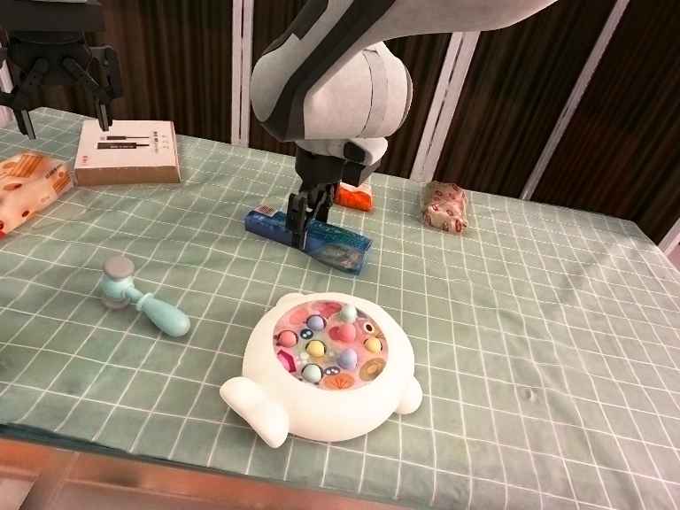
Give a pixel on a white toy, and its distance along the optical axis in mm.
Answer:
[336,360], 506 mm

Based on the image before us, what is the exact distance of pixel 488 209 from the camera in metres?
0.939

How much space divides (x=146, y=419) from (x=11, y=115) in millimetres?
887

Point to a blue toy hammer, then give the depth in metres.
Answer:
(119, 281), 0.531 metres

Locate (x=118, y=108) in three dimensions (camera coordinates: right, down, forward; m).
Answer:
(-0.536, -0.354, 1.041)

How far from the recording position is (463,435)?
1.640 feet

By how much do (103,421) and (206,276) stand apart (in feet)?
0.795

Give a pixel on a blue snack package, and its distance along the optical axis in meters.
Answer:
(328,240), 0.678 meters

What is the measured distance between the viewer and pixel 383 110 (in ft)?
1.537

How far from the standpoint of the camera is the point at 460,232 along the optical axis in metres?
0.848

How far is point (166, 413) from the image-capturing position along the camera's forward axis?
461mm

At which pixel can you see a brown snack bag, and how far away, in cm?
(448,216), 82.2 cm

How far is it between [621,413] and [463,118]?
0.724 m

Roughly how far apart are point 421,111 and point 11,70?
90.8 cm

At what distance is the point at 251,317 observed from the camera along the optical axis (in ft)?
1.934

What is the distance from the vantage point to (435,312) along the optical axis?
65.8cm

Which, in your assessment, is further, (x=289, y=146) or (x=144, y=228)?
(x=289, y=146)

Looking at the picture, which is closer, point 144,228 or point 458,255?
point 144,228

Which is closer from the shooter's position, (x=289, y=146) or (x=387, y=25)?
(x=387, y=25)

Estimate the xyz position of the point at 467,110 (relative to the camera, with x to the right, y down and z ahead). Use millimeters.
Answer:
(304, -347, 1031)

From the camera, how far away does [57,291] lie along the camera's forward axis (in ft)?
1.868
